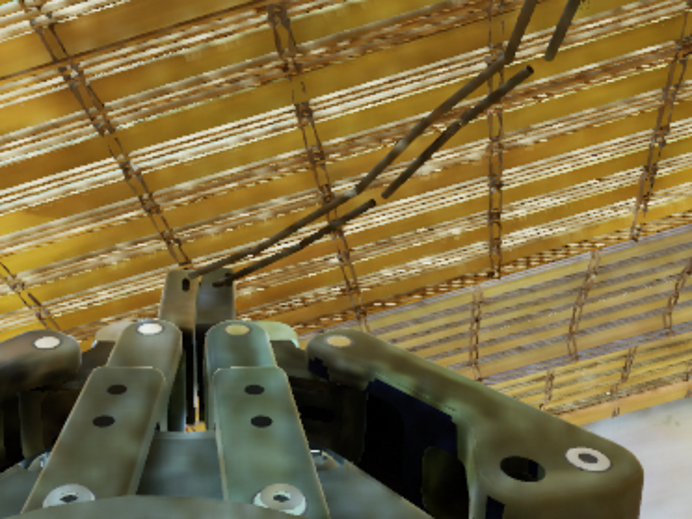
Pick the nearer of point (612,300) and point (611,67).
point (611,67)
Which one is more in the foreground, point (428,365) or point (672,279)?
point (428,365)
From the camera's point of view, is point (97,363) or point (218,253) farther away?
point (218,253)
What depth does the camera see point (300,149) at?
about 22.6 centimetres
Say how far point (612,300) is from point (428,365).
about 29.7 centimetres
